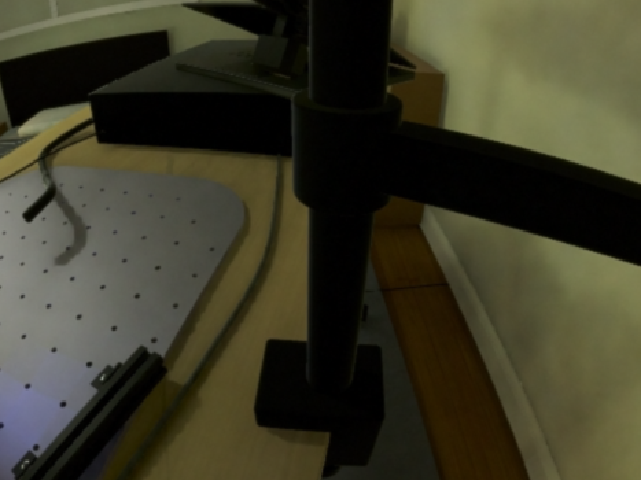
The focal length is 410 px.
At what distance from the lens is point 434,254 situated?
1.912m

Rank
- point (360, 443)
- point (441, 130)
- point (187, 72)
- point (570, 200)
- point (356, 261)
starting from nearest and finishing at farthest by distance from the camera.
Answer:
point (570, 200), point (441, 130), point (356, 261), point (360, 443), point (187, 72)

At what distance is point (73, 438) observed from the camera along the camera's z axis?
0.632 ft

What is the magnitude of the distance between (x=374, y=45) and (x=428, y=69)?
173.2cm

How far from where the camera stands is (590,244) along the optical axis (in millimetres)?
122

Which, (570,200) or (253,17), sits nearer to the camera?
(570,200)

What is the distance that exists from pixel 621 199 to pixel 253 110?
474 millimetres

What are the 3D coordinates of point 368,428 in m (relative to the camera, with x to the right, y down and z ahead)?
(0.030, 0.116, 0.231)

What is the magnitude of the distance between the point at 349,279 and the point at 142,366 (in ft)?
0.506

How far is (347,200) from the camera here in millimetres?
148

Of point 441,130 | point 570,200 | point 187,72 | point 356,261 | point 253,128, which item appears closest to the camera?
point 570,200

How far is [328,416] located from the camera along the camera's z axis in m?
0.225

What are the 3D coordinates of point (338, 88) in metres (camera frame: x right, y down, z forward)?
(0.006, -0.051, 0.130)

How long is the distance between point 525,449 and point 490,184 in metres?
1.303

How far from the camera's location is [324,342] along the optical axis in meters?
0.206

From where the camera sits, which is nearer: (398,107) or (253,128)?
(398,107)

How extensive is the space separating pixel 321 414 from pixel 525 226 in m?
0.160

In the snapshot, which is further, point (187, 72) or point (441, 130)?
point (187, 72)

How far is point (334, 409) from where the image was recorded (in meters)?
0.227

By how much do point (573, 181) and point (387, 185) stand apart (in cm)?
6.7

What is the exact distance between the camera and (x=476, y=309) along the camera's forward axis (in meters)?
1.465

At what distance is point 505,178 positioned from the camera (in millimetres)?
125

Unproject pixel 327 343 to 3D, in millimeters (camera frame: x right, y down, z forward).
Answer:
(4, 54, 206)
